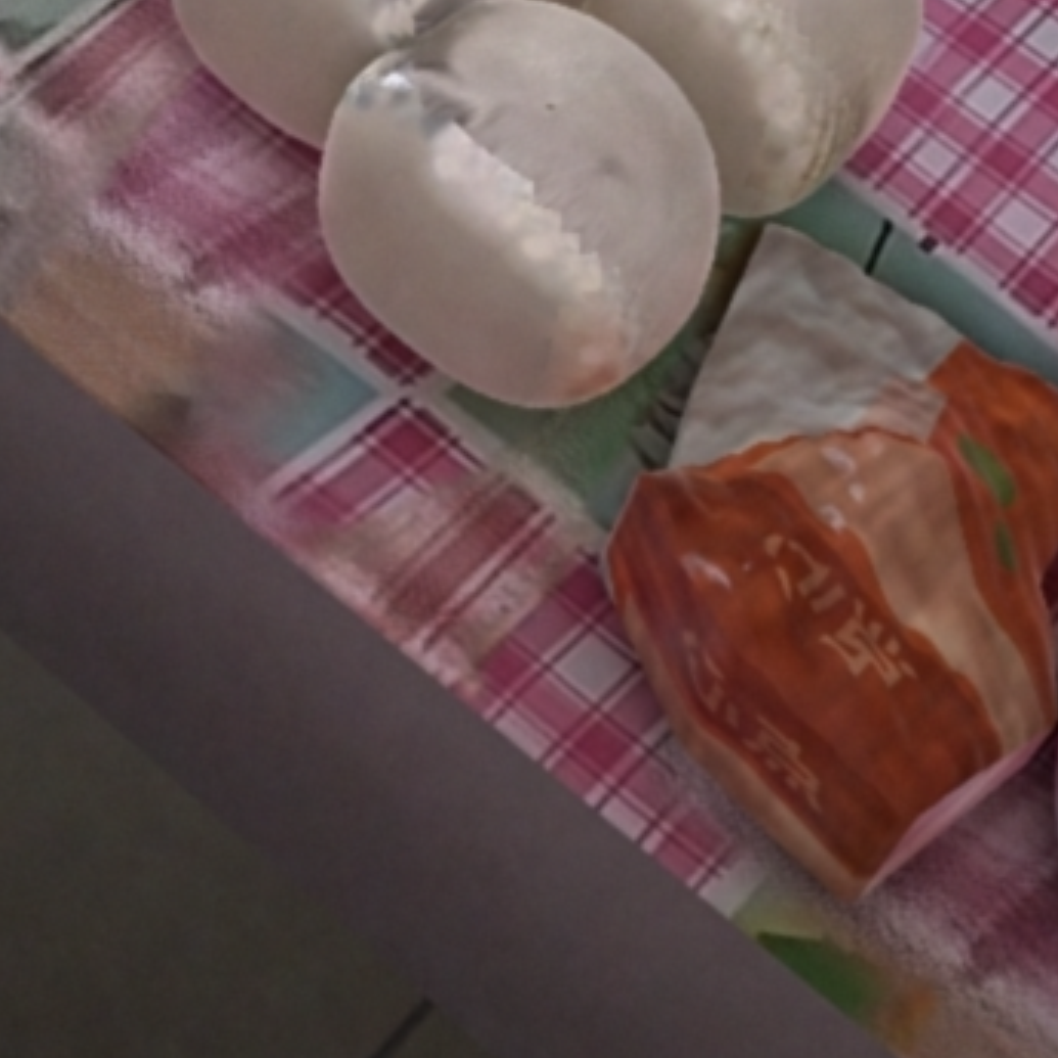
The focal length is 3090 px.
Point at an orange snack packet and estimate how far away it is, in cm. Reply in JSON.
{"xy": [814, 446], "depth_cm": 67.1}
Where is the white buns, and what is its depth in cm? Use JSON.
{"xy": [587, 148], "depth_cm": 65.8}
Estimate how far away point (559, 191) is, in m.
0.652
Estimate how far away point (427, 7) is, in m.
0.685
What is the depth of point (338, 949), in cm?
140.4
